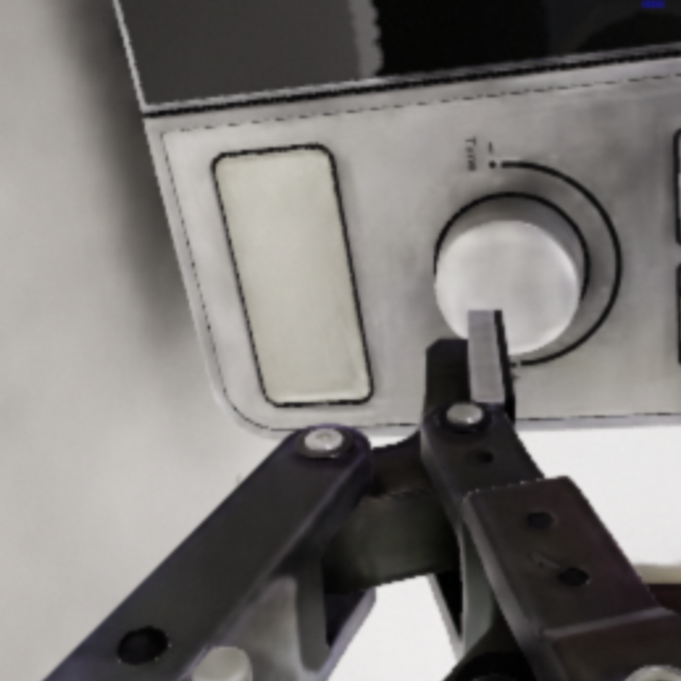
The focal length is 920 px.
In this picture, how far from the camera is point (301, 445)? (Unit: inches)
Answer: 4.6 inches
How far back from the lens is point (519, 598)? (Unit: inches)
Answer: 3.2 inches
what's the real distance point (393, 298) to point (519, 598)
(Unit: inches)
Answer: 4.8 inches
